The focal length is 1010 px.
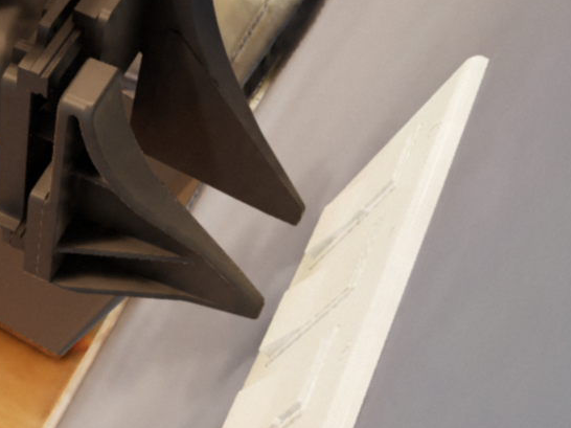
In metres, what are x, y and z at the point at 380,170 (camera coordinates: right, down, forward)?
(0.034, -0.016, 0.368)

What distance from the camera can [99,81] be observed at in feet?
0.973

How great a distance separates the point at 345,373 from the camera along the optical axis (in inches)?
10.59

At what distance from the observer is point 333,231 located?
1.230 ft

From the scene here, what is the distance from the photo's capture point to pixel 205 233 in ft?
1.152

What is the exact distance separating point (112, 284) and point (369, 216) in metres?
0.098

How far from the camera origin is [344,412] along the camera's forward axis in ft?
0.853

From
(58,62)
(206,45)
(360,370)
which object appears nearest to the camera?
(360,370)

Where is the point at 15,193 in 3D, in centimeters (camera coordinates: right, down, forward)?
(-9.4, -0.7, 35.0)

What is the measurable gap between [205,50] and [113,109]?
6.7 centimetres

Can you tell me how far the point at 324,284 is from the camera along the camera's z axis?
1.132 ft

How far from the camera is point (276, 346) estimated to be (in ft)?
1.161

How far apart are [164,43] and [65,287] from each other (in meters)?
0.095

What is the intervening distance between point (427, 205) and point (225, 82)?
0.341ft

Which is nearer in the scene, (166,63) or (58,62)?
(58,62)

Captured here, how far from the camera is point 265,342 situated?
1.177 ft

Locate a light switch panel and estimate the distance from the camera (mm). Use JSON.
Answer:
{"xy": [377, 278], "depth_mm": 293}

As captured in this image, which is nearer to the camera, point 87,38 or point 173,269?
point 87,38

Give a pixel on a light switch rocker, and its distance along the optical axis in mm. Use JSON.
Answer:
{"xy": [303, 307], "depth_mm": 349}
